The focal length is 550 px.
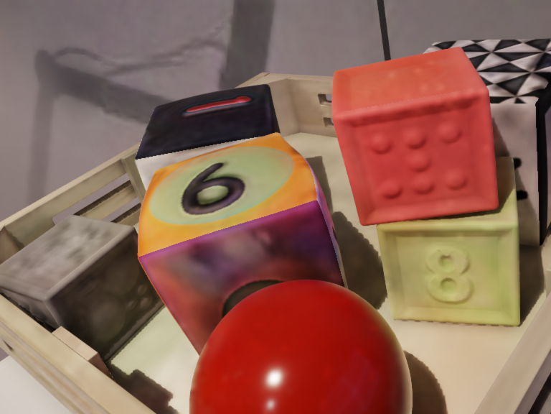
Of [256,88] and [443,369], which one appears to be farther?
[256,88]

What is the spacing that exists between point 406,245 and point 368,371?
0.271 ft

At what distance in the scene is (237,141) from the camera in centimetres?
28.8

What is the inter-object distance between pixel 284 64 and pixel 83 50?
1.115ft

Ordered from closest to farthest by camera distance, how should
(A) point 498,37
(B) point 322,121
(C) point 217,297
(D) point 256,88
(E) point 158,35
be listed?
(C) point 217,297, (D) point 256,88, (B) point 322,121, (A) point 498,37, (E) point 158,35

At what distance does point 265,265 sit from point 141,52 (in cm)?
69.1

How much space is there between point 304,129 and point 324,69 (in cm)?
30.6

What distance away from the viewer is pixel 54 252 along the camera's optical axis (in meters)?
0.279

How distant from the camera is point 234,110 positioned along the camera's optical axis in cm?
31.1

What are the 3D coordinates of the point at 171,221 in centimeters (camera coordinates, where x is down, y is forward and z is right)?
(0.6, 22.6, -4.3)

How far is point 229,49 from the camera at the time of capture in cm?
77.3

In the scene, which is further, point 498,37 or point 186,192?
point 498,37

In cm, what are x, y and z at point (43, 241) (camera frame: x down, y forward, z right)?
(1.8, 29.2, -12.3)

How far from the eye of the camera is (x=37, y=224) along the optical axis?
0.342 metres

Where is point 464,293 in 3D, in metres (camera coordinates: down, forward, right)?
(0.037, 0.234, 0.080)

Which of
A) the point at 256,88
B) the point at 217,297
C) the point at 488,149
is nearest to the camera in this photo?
the point at 488,149

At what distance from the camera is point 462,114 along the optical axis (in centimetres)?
20.0

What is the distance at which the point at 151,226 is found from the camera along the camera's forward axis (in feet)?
0.749

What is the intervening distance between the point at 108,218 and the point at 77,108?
9.17 inches

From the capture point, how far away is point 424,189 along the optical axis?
0.711ft

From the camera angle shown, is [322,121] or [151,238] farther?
[322,121]

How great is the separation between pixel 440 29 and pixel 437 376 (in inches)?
20.81

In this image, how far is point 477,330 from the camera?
23.8 centimetres
